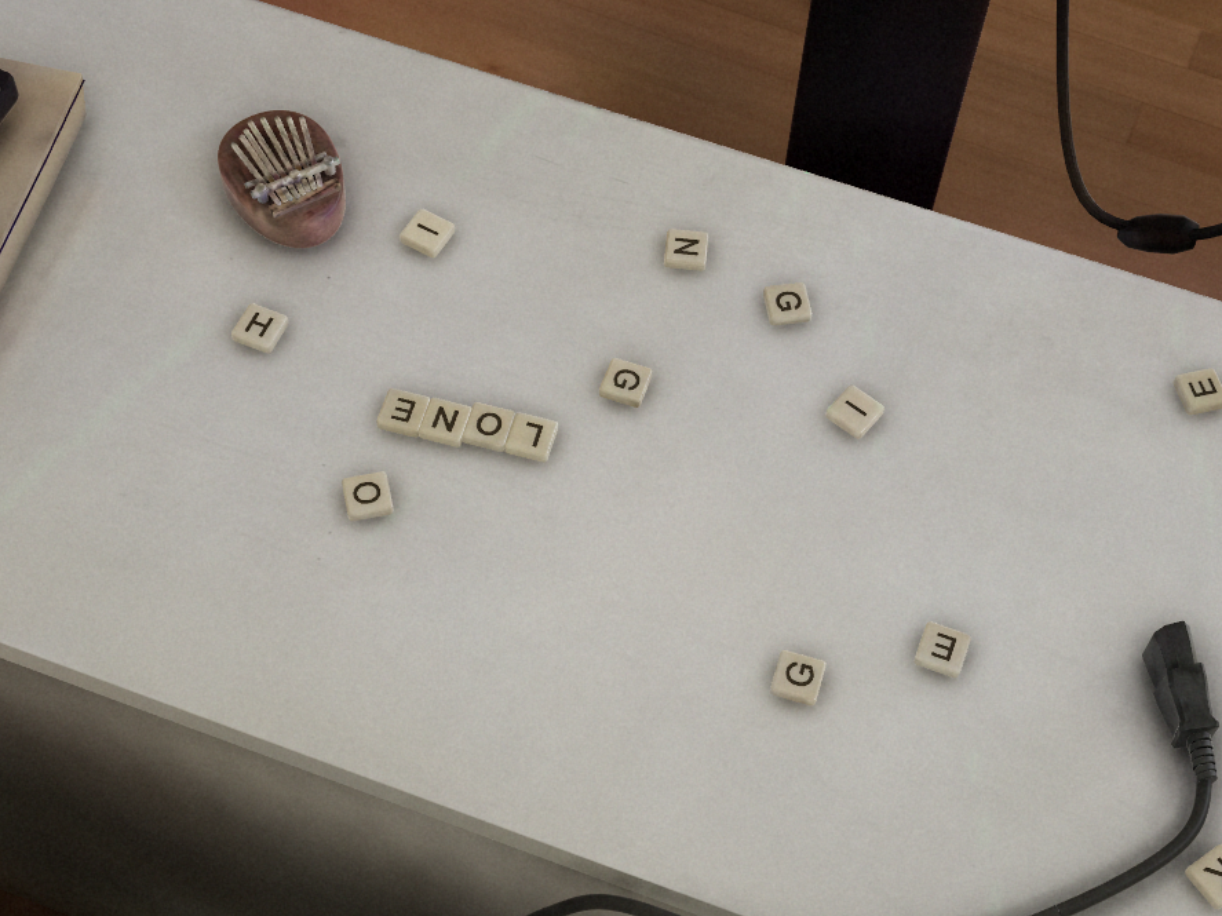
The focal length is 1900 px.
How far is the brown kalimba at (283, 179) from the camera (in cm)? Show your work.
Physical size ≈ 5.5 cm
Opposite edges: (225, 194), (341, 166)
Size in the image = √((341 − 225)² + (194 − 166)²) = 119 px
Depth = focal length × physical size / size in the image = 1900 × 5.5 / 119 = 87.8 cm
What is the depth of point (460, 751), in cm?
76.0
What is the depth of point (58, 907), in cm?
122.4
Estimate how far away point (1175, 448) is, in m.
0.842
